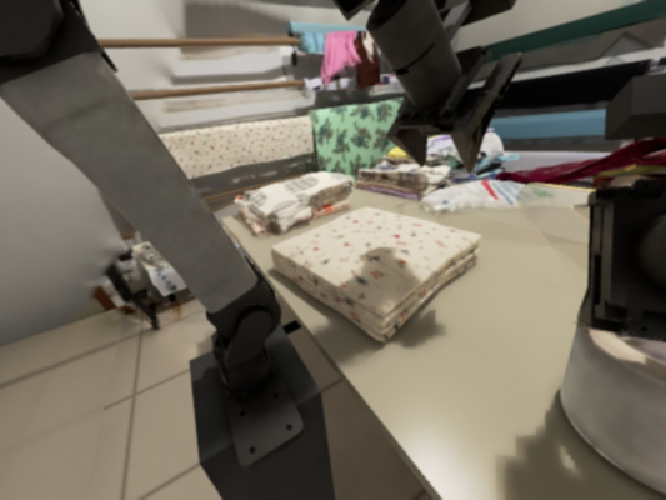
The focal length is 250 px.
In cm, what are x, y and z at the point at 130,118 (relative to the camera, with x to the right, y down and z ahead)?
(-13.2, -8.5, 14.9)

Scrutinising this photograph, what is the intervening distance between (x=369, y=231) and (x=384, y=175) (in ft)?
1.73

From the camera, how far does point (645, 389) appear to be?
0.666 ft

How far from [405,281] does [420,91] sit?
0.24 m

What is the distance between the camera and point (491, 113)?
31.0cm

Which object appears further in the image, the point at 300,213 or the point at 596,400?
the point at 300,213

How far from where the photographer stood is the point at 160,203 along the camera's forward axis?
176 mm

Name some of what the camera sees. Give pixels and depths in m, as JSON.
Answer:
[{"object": "maroon cloth", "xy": [631, 153], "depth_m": 0.672}, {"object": "white printed folded fabric", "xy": [273, 205], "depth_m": 0.723}]

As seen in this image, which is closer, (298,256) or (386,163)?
(298,256)

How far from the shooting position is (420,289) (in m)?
0.39

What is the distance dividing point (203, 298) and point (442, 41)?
34.1 centimetres

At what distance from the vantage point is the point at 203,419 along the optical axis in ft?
0.89

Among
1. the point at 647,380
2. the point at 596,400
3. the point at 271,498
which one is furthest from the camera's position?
the point at 271,498

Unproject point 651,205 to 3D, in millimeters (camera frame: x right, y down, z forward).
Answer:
(197, -27, 175)

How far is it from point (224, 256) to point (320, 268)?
0.22 m

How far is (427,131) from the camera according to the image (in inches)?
12.41

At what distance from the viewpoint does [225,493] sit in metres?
0.27

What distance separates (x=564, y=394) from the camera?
279mm
